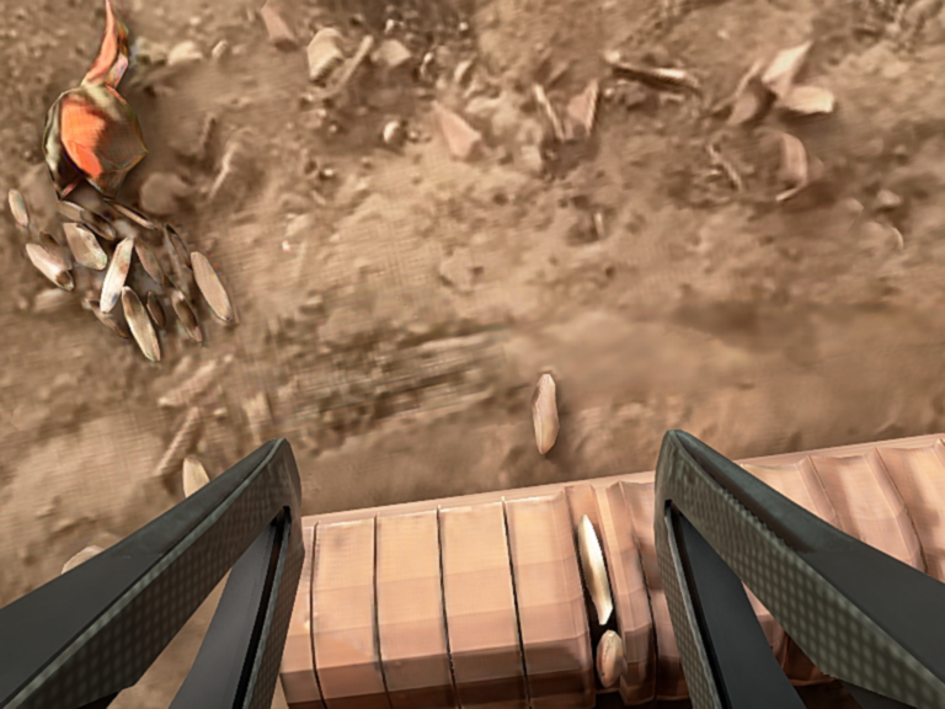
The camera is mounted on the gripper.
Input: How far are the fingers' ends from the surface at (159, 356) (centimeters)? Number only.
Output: 14.1
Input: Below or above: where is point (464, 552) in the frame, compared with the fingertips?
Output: Below.
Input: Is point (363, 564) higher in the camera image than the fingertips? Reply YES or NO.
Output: NO.
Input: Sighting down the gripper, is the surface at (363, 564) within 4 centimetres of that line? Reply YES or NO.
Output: NO.
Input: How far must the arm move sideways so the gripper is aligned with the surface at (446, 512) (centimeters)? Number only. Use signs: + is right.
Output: -0.8
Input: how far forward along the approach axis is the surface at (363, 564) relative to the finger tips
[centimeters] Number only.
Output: 3.4
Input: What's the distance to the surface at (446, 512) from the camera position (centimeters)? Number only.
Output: 17.6
